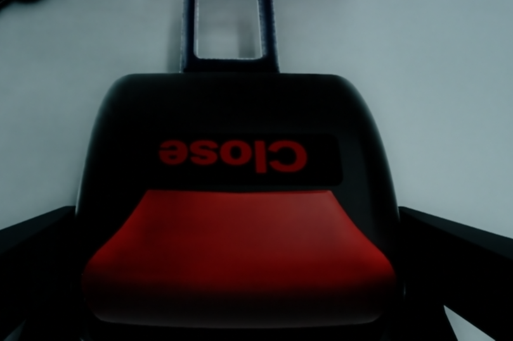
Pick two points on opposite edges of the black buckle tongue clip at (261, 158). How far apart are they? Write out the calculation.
True span ≈ 4.6 cm
Edges: (84, 158), (387, 158)
Span in the image = 387 - 84 = 303 px
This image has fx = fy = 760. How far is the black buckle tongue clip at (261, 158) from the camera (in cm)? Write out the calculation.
Depth = focal length * true span / span in the image = 760 * 4.6 / 303 = 11.5 cm
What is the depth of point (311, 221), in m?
0.11
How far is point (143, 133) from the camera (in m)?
0.12
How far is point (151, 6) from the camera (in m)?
0.19
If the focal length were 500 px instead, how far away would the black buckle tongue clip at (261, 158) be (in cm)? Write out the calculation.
Depth = focal length * true span / span in the image = 500 * 4.6 / 303 = 7.6 cm
